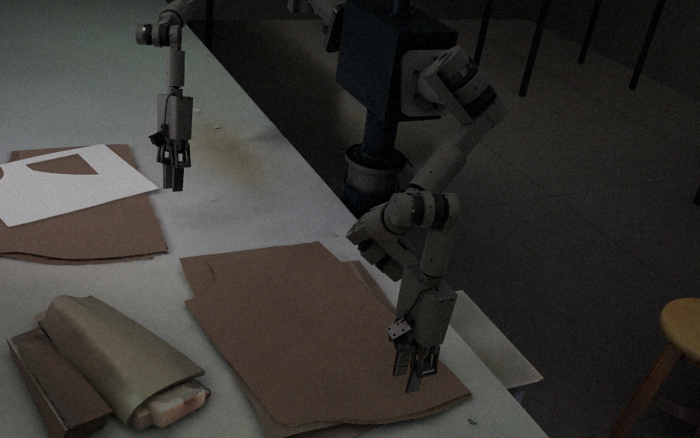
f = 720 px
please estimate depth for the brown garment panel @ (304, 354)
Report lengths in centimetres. About 135 cm
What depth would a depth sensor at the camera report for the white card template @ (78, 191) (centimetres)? About 176 cm
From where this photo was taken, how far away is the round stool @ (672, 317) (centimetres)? About 199 cm
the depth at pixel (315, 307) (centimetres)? About 148 cm
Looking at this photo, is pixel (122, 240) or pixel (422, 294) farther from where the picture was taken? Pixel (122, 240)
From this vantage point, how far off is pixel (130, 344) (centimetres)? About 124 cm
